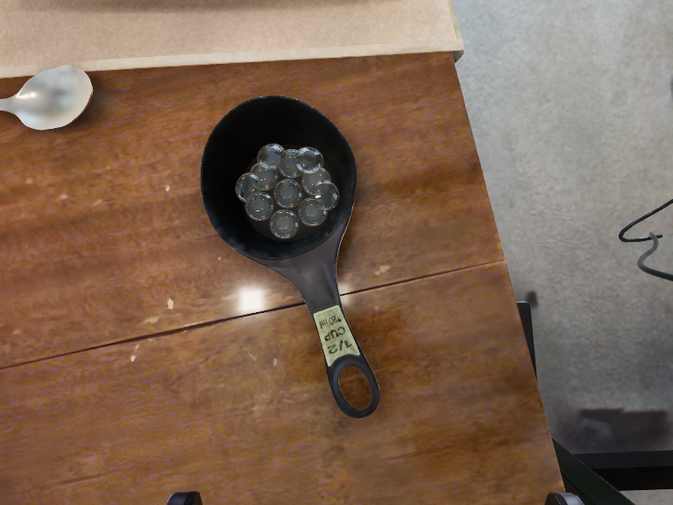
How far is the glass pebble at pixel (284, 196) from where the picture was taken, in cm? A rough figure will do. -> Close to 23 centimeters.
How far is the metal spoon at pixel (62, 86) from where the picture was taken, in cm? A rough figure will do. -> Close to 24 centimeters.
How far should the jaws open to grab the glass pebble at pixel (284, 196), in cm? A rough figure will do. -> My estimate is 2 centimeters.
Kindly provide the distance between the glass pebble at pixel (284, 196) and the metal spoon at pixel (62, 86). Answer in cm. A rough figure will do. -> Roughly 16 centimeters in a straight line.
